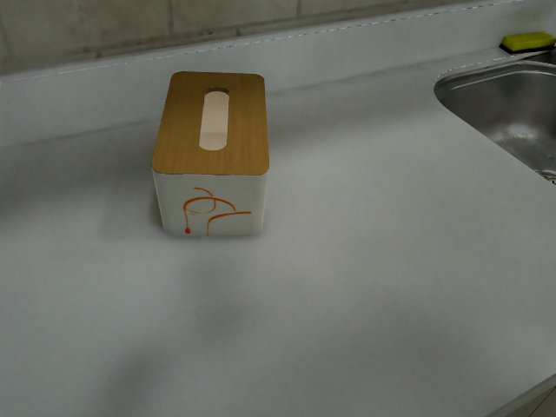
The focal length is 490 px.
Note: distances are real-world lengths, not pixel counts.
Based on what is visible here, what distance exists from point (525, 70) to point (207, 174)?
2.652 ft

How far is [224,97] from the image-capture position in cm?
69.0

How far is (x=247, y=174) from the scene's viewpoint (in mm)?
507

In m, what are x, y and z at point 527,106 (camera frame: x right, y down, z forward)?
(0.537, -0.219, 1.050)

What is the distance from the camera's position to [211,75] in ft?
2.165

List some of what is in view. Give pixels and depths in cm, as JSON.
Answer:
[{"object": "white tissue box", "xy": [206, 206], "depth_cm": 53.7}, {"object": "yellow sponge", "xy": [529, 42], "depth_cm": 100.7}, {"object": "slotted wooden lid", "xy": [252, 129], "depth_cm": 56.9}]

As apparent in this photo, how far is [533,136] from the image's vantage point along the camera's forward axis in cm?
107.3

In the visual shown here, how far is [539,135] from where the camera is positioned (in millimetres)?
1069

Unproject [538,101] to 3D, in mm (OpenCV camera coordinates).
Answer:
(554, -228, 1040)

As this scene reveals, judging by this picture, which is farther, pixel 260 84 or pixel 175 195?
pixel 260 84

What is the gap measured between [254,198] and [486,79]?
2.182 ft

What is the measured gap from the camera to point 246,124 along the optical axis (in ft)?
1.888

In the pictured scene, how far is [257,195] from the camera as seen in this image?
0.531 m

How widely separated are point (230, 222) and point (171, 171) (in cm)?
9.5

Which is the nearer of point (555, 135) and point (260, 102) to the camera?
point (260, 102)

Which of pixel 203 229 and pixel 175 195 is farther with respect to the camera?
pixel 203 229

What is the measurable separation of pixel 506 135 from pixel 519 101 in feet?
0.248

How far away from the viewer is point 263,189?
53.0 centimetres
